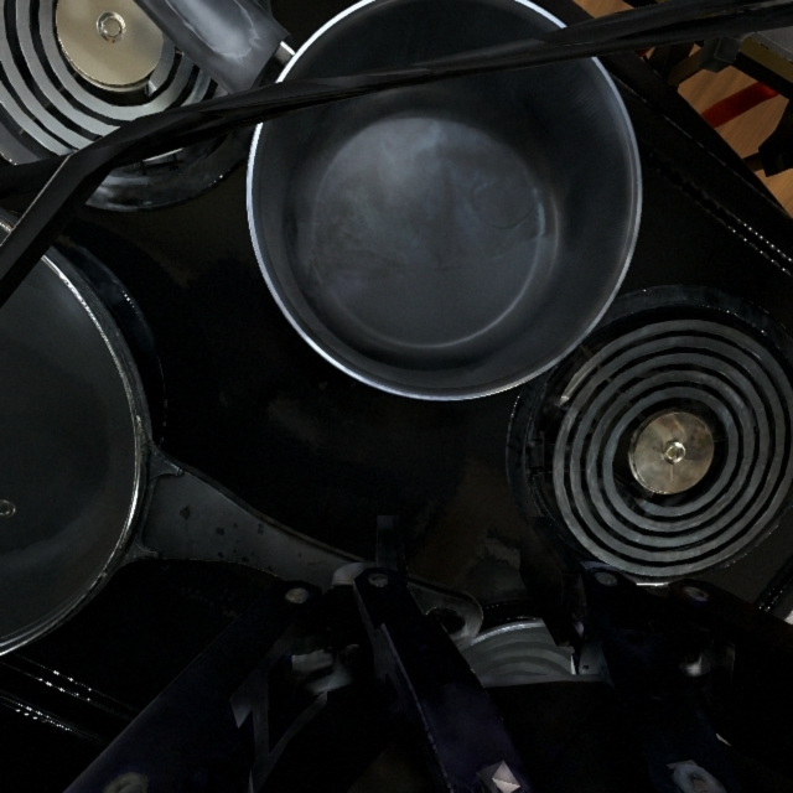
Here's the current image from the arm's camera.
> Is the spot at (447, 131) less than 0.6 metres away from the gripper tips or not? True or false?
True.
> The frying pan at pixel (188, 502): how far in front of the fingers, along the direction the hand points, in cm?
~11.0 centimetres.
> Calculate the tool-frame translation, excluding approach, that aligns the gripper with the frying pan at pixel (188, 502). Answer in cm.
13.0 centimetres left / 3.0 centimetres down.
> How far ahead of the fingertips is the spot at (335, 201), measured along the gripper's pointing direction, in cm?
~18.0 centimetres.
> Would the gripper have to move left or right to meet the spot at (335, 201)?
Left.
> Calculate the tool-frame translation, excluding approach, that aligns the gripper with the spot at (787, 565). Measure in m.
0.293 metres right / 0.123 metres down.
